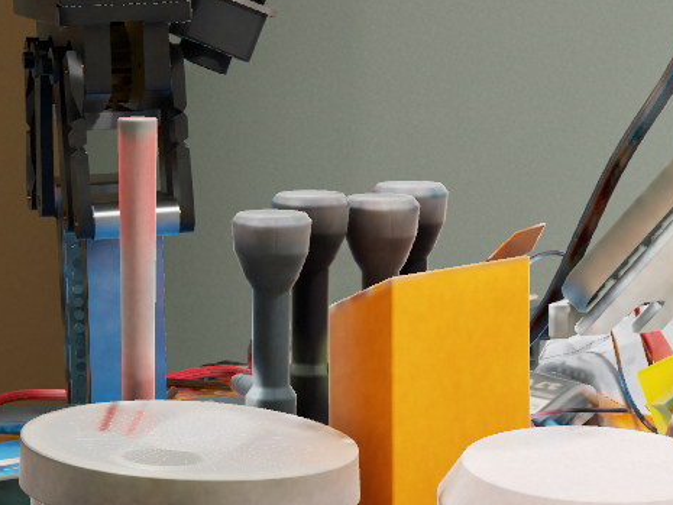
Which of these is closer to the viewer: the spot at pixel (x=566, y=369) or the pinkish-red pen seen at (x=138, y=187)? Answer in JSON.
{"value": "pinkish-red pen seen at (x=138, y=187)"}
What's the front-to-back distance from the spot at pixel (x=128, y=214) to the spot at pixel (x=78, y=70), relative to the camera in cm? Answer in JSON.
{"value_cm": 33.9}
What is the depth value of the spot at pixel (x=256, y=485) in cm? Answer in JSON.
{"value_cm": 64.6}
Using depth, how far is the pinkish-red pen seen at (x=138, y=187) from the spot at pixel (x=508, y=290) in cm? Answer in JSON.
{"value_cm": 7.7}
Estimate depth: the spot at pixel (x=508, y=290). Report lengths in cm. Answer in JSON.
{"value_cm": 70.6}
